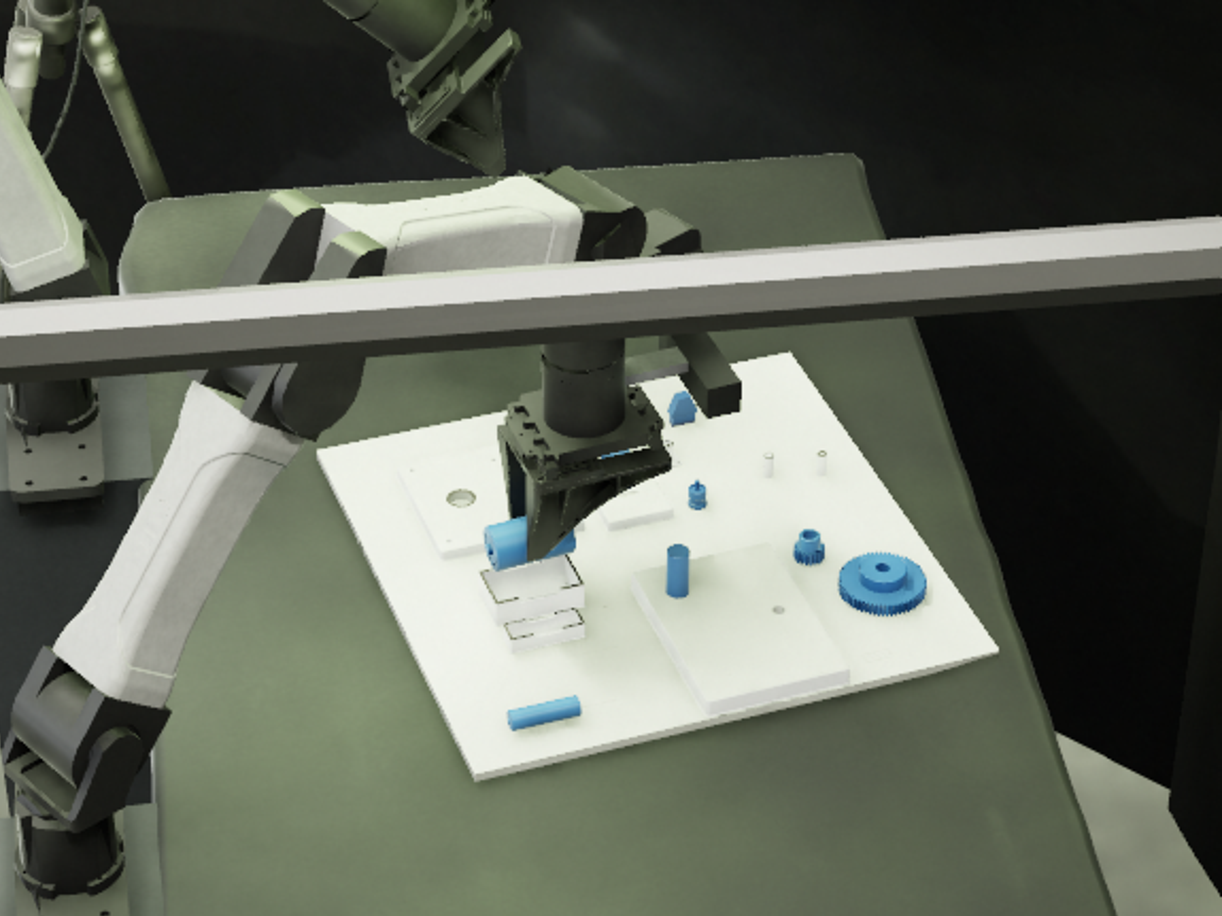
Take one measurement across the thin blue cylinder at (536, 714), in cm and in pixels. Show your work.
Actual span: about 5.0 cm
Edge pixels: (508, 721), (579, 705)
Span in the image = sqrt((579 - 508)^2 + (721 - 705)^2) = 73 px
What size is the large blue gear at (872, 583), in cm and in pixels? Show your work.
Actual span: about 6.3 cm
Edge pixels: (837, 583), (926, 583)
Span in the image = 926 - 837 = 89 px
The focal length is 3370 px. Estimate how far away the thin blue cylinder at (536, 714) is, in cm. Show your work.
Distance from the camera = focal length * actual span / span in the image = 3370 * 5.0 / 73 = 230.8 cm
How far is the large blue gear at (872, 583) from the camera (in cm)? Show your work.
Distance from the camera = focal length * actual span / span in the image = 3370 * 6.3 / 89 = 238.6 cm
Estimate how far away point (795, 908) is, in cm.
215.3
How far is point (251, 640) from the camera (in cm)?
236.8
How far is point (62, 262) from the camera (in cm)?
244.3
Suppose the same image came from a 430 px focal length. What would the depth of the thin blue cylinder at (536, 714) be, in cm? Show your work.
Distance from the camera = focal length * actual span / span in the image = 430 * 5.0 / 73 = 29.5 cm
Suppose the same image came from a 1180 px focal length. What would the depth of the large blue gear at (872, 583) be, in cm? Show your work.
Distance from the camera = focal length * actual span / span in the image = 1180 * 6.3 / 89 = 83.5 cm
